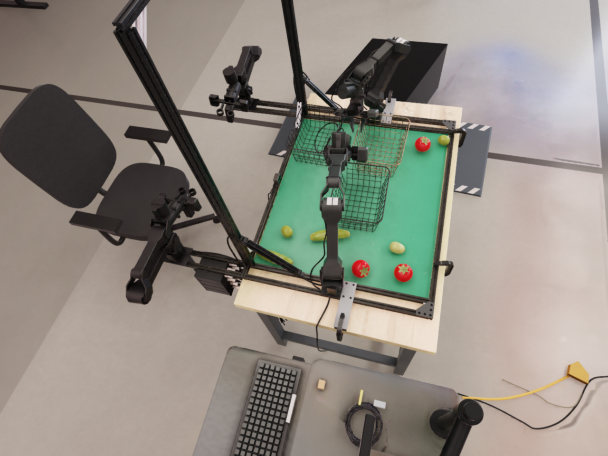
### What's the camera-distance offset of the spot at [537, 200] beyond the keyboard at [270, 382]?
About 1.18 meters

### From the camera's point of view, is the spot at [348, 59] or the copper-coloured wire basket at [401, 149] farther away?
The spot at [348, 59]

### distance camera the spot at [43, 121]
About 1.89 meters

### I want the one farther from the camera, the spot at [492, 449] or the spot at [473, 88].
The spot at [473, 88]

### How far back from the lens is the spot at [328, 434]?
About 1.19 meters

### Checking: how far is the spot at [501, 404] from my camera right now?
About 1.98 meters

